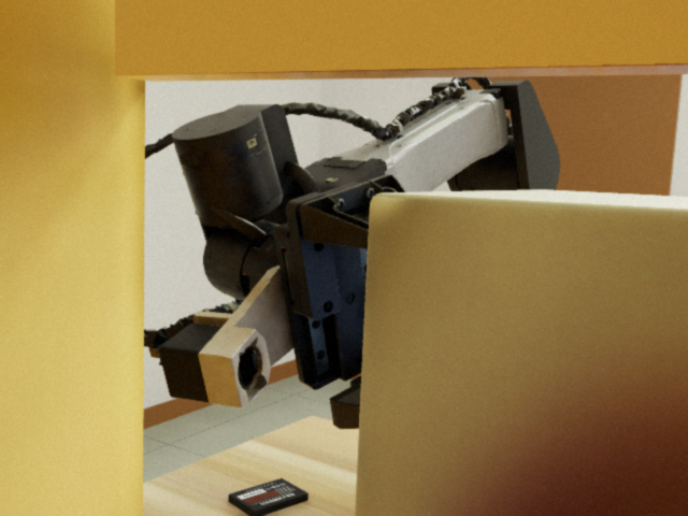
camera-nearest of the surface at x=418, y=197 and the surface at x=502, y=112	the surface at x=418, y=197
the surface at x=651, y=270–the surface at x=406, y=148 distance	365 millimetres
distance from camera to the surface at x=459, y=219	276 millimetres
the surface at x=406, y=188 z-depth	587 millimetres
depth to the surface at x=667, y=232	236 millimetres
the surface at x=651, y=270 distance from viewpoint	239 millimetres
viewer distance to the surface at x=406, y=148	590 millimetres
